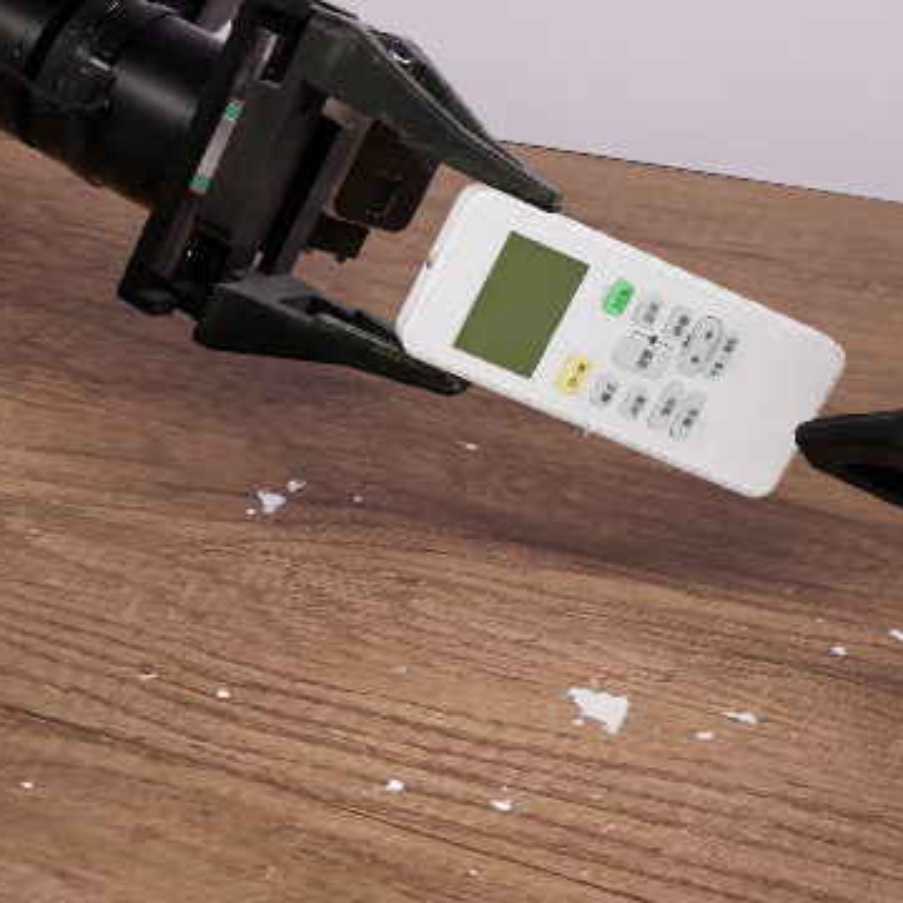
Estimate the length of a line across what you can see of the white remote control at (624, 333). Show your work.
Real size ≈ 5.4 cm
Endpoints: (585, 428), (656, 258)
Apparent size = √((656 - 585)² + (428 - 258)²) = 184 px
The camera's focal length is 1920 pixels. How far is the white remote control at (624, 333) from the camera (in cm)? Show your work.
Depth = focal length · real size / apparent size = 1920 · 5.4 / 184 = 56.3 cm
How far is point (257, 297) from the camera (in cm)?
56.2
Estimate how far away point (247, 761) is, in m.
0.59
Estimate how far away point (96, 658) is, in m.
0.64
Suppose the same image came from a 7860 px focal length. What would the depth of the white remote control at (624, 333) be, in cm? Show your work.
Depth = focal length · real size / apparent size = 7860 · 5.4 / 184 = 230.7 cm
